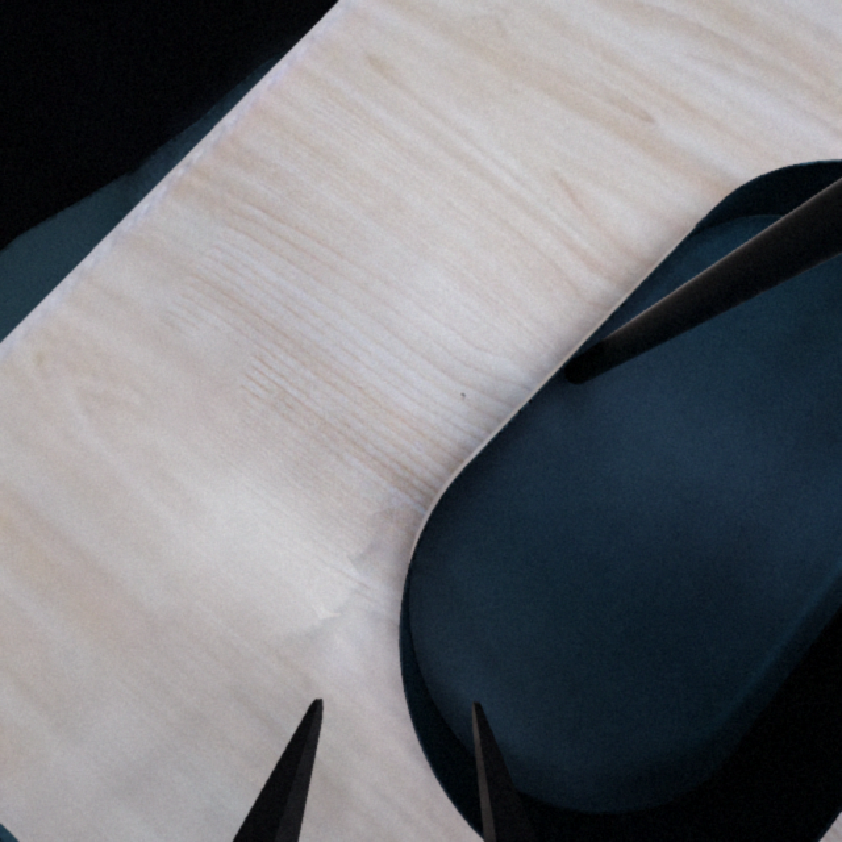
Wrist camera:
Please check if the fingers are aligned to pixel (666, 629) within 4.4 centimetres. nope
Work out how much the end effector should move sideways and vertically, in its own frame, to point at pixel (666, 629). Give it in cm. right by 10.5 centimetres, down by 2.9 centimetres
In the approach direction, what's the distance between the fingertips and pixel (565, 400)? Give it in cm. 8.8 centimetres
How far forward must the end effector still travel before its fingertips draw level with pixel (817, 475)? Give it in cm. 7.5 centimetres
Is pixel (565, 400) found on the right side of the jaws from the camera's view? yep
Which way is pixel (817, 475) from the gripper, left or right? right
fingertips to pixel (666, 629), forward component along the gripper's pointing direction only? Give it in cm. 5.0 centimetres
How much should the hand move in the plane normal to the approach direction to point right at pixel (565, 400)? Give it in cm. right by 7.0 centimetres, up by 5.8 centimetres
